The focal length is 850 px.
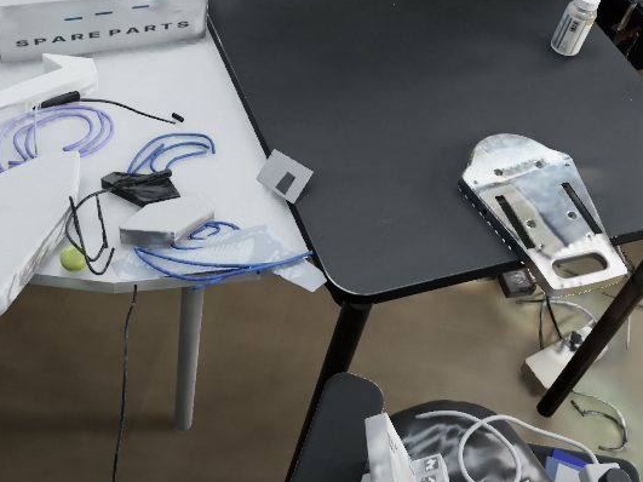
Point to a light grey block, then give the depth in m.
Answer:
[156,229], 1.112 m

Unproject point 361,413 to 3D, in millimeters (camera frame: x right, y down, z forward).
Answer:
(53, 228, 1136)

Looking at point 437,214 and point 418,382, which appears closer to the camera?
point 437,214

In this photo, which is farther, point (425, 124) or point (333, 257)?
point (425, 124)

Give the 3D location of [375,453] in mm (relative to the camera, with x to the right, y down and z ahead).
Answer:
(64, 251, 1013)

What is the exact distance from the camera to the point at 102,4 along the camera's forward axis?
4.194ft

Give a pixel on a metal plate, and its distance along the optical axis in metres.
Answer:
[556,210], 1.234 metres

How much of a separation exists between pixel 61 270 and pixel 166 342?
79.3cm

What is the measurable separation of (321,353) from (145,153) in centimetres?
81.3

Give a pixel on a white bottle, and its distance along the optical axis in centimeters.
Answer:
[583,23], 143.6 centimeters

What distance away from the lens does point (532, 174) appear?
50.00 inches

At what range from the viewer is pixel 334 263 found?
1.138 meters

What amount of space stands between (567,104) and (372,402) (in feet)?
2.002

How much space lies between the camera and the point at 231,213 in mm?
1189

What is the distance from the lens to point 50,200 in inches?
43.05

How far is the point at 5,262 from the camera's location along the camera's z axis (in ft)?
3.371

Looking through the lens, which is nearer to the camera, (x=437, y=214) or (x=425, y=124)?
(x=437, y=214)

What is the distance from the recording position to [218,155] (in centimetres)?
125.2

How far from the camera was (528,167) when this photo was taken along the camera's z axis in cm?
127.8

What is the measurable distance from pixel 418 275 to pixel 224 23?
0.559 meters
